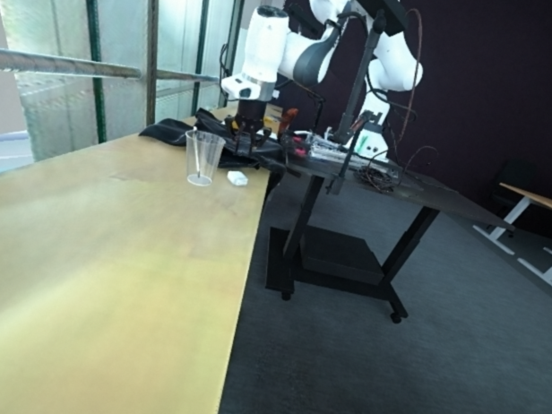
**The surface at column 353, row 276 closer than 190 cm to the lens? True or false?**
true

**The black cable coil at column 383, row 180 closer than 50 cm to the lens? True or false?**
false

**The clear plastic cup at column 208, row 147 closer than 22 cm to the lens? True or false?**
false

**The surface at column 400, row 47 closer than 30 cm to the lens? True or false?**
false

**The surface at column 73, row 364 closer than 13 cm to the lens? True or false?**
false

**The surface at column 190, row 345 closer than 50 cm to the lens? True or false?**
true

**Does the surface at column 470, row 318 or the surface at column 314, row 280 sit farther from the camera?**
I think the surface at column 470, row 318.

